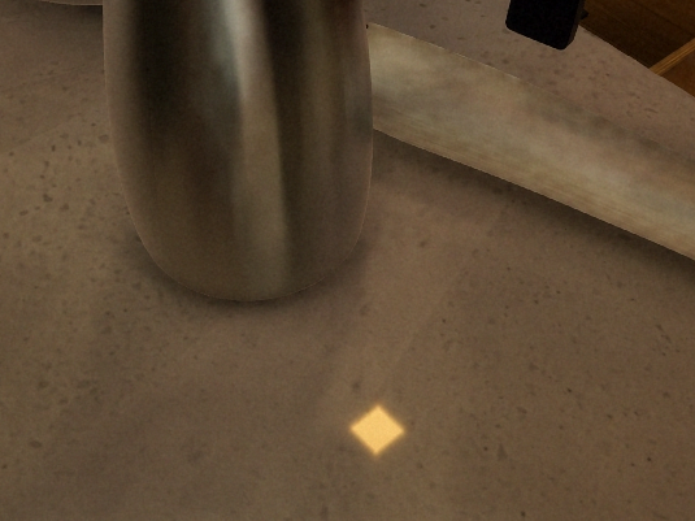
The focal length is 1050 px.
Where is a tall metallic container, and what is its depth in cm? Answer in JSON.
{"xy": [283, 96], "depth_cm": 29.7}
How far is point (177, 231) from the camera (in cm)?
33.2
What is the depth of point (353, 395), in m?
0.338
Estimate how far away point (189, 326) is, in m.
0.353
